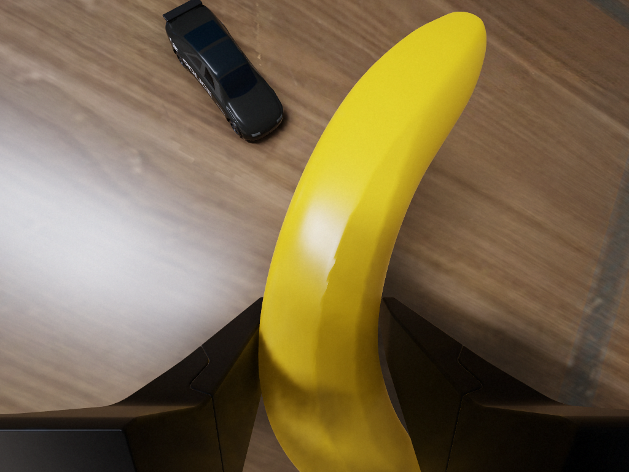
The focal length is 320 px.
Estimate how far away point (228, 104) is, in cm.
16.6
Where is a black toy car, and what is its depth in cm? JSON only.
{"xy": [207, 62], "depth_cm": 16.0}
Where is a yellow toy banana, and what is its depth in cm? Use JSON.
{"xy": [352, 165], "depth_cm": 8.5}
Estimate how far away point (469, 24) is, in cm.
9.9
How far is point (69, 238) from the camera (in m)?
0.157
